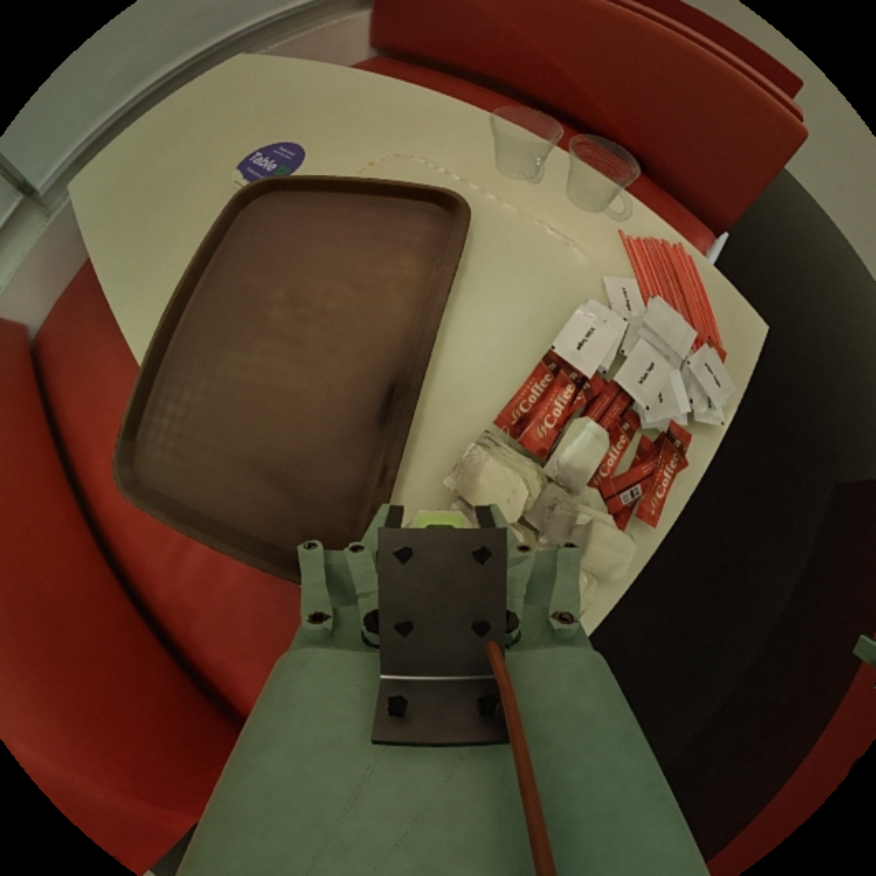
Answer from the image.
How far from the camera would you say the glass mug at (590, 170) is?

11.2 in

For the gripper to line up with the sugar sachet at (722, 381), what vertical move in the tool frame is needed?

3.1 in up

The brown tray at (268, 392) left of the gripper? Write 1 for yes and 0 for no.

1

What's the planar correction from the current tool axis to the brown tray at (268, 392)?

6.2 in left, 2.3 in up

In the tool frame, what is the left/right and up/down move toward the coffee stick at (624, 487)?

6.1 in right, 0.6 in down

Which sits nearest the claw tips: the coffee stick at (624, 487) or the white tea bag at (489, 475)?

the white tea bag

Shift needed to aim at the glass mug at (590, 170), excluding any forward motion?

6.2 in right, 11.6 in up

